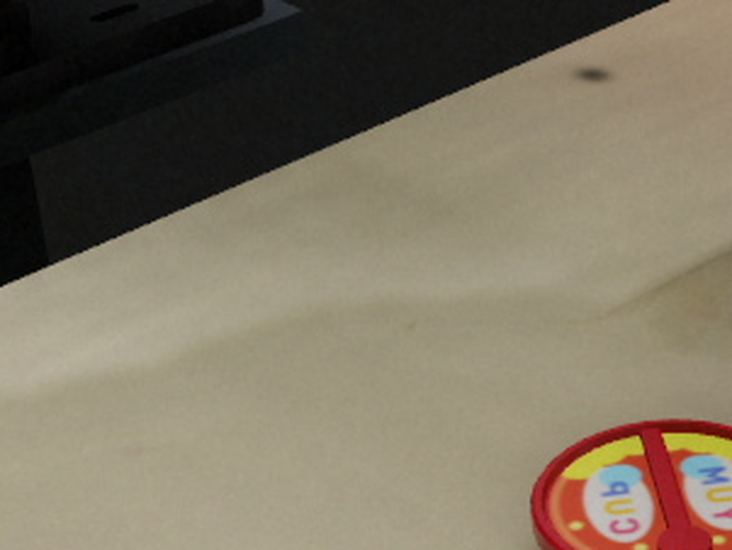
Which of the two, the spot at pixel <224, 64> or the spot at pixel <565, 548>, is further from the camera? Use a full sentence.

Of the spot at pixel <224, 64> and the spot at pixel <565, 548>, the more distant from the viewpoint is the spot at pixel <224, 64>.

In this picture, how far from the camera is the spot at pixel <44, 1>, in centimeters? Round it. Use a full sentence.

In camera coordinates, the spot at pixel <44, 1> has a depth of 64 cm.

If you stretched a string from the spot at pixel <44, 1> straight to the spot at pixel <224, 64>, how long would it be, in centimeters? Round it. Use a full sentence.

Measured point to point, the spot at pixel <44, 1> and the spot at pixel <224, 64> are 6 cm apart.

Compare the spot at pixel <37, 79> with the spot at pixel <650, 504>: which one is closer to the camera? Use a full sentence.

Of the spot at pixel <37, 79> and the spot at pixel <650, 504>, nearest the camera position is the spot at pixel <650, 504>.

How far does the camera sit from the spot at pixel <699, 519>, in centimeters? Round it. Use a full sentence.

The spot at pixel <699, 519> sits 39 cm from the camera.

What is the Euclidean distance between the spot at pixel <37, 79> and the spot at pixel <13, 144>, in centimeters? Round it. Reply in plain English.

Straight-line distance, the spot at pixel <37, 79> to the spot at pixel <13, 144>: 2 cm.

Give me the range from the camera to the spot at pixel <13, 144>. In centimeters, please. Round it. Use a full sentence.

Along the camera's viewing axis, the spot at pixel <13, 144> is 60 cm out.

